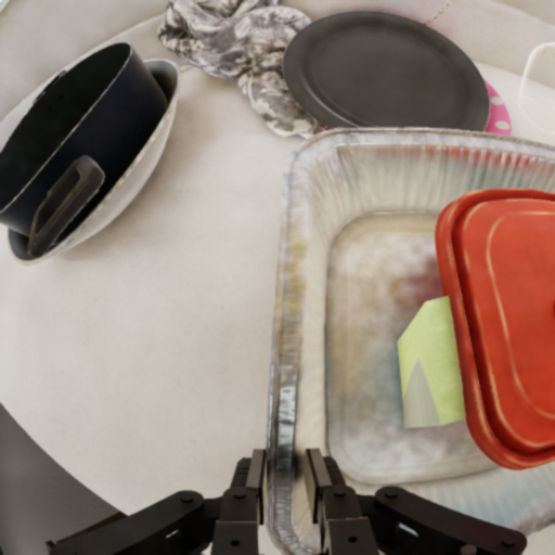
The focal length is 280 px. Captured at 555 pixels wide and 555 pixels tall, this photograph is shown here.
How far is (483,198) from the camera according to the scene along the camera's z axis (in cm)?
13.1

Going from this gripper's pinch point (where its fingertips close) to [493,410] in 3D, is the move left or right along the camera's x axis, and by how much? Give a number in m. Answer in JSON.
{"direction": "right", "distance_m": 0.090}

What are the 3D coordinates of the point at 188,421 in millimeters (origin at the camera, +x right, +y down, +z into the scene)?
(-70, 112, 188)

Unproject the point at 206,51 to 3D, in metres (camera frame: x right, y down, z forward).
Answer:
(-0.077, -0.246, 0.223)

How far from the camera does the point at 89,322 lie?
23.5 centimetres

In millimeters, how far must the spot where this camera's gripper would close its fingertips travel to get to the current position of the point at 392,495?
59

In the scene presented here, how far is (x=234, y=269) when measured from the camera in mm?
213

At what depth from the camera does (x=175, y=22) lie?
0.668ft

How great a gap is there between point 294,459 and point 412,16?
448 mm

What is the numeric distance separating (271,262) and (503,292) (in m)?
0.156

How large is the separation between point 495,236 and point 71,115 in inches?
19.97

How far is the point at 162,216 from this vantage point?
9.72 inches

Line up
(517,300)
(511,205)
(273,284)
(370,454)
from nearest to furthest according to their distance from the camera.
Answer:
(517,300) < (511,205) < (370,454) < (273,284)

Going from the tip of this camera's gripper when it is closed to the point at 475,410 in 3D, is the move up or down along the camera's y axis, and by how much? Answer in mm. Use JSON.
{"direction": "up", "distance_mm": 38}

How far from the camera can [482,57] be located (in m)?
0.215

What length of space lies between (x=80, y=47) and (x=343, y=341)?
60.0 centimetres

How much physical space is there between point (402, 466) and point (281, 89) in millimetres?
356

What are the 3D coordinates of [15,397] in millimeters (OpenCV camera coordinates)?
(-375, 172, 241)

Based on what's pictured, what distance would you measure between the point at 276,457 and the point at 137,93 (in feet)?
0.956

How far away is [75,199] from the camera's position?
130mm

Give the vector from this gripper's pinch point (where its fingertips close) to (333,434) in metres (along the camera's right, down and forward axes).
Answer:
(0.033, 0.010, 0.049)

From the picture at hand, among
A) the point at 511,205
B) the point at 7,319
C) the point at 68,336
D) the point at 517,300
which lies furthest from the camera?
the point at 7,319

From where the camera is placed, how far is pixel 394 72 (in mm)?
214

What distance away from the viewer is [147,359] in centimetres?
20.9

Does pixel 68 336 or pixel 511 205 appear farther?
pixel 68 336

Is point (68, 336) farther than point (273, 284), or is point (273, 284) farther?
point (68, 336)

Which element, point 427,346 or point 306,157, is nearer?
point 427,346
